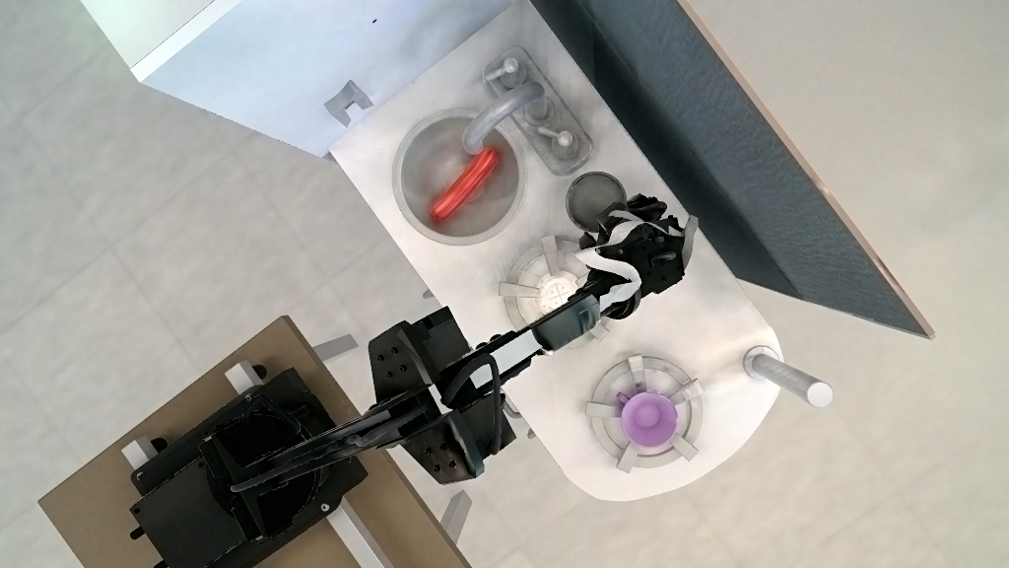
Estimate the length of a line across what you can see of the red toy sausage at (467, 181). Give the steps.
Physical size ~ 10.7 cm
Edge pixels: (435, 217), (494, 152)
Size in pixels = sqrt((494 - 435)**2 + (217 - 152)**2) = 88 px
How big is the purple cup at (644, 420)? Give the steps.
Physical size ~ 6.4 cm
Edge pixels: (620, 420), (678, 420)
Size in pixels = 678 - 620 = 58 px
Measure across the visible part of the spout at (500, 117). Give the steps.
Physical size ~ 9.5 cm
Edge pixels: (462, 139), (545, 93)
Size in pixels = sqrt((545 - 462)**2 + (139 - 93)**2) = 95 px
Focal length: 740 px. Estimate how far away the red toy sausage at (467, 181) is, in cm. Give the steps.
Depth = focal length * physical size / size in pixels = 740 * 10.7 / 88 = 90.0 cm
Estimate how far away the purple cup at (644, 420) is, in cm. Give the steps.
Depth = focal length * physical size / size in pixels = 740 * 6.4 / 58 = 81.7 cm
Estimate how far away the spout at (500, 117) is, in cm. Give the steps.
Depth = focal length * physical size / size in pixels = 740 * 9.5 / 95 = 74.0 cm
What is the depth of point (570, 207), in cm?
79.3
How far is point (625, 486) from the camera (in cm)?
87.1
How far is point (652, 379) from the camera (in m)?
0.86
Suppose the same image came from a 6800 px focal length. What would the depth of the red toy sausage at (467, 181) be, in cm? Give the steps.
Depth = focal length * physical size / size in pixels = 6800 * 10.7 / 88 = 826.8 cm
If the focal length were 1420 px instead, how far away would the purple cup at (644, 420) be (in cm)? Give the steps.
Depth = focal length * physical size / size in pixels = 1420 * 6.4 / 58 = 156.7 cm
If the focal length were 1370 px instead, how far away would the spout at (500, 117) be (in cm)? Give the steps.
Depth = focal length * physical size / size in pixels = 1370 * 9.5 / 95 = 137.0 cm
